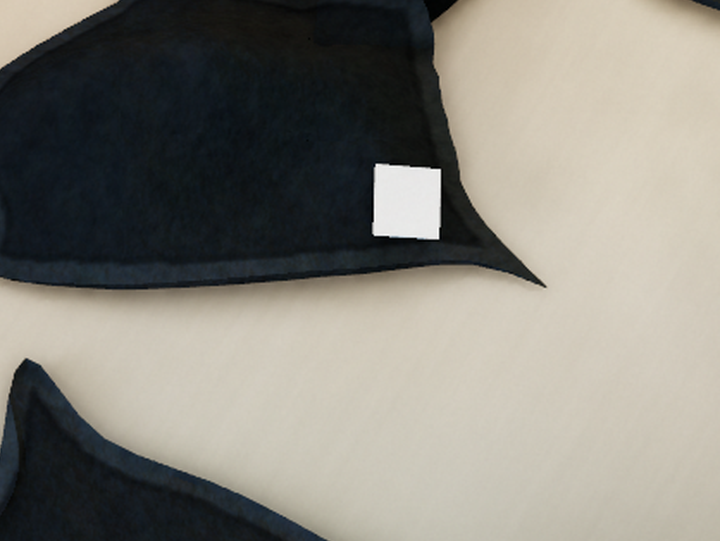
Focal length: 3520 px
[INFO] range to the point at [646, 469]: 1.66 meters
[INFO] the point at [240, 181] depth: 1.72 meters
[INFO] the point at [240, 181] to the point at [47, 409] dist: 0.15 meters
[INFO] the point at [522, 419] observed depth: 1.68 meters
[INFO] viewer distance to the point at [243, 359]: 1.69 meters
